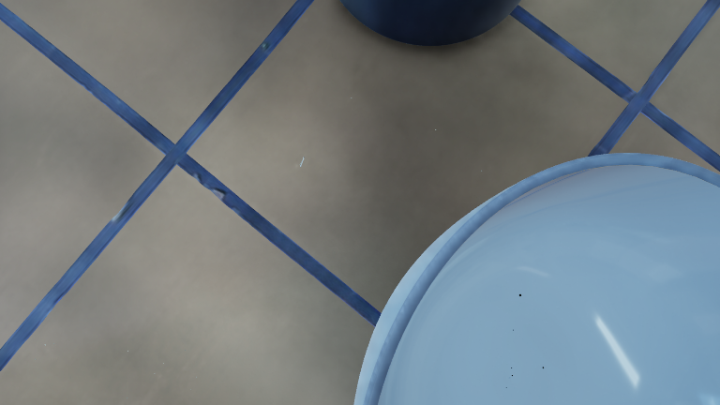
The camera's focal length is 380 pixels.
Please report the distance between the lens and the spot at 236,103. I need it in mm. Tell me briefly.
The camera is 277 mm from the spot at 236,103.

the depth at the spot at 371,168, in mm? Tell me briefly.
Around 273 mm.

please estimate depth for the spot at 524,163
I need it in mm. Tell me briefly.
Approximately 274 mm.

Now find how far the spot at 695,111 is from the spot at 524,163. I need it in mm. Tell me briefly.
They're about 131 mm apart.

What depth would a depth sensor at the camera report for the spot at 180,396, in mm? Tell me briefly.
It's roughly 260 mm from the lens.

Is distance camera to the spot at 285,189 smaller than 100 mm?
No

